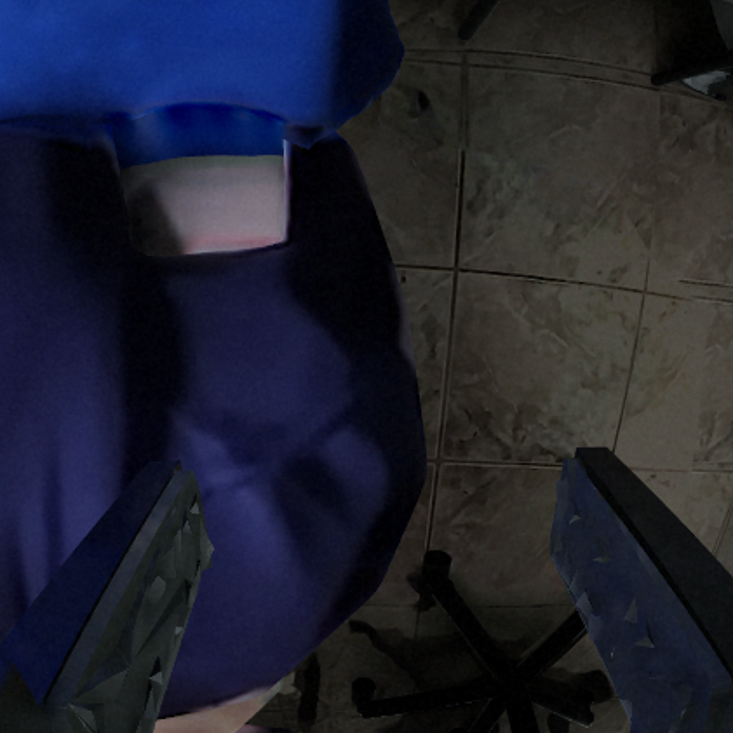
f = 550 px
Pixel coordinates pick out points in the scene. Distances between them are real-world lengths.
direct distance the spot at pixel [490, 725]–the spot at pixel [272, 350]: 49.8 in
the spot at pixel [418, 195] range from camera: 33.4 in
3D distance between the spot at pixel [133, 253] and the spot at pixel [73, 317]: 0.7 in
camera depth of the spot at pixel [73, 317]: 3.4 in
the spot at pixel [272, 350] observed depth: 4.1 in
